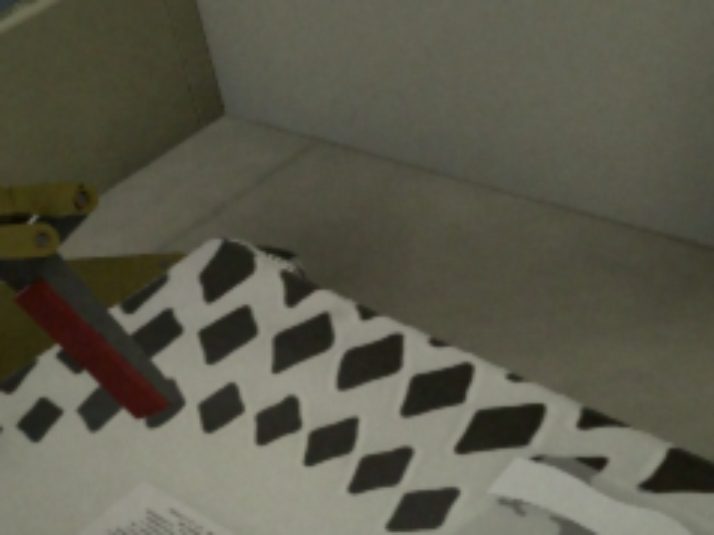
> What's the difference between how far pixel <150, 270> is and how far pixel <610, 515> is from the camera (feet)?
2.2 feet
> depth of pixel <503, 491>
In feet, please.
1.7 feet
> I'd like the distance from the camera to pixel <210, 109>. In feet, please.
6.6 feet
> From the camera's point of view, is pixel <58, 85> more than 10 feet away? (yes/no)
No
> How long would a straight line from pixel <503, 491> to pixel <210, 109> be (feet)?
5.1 feet
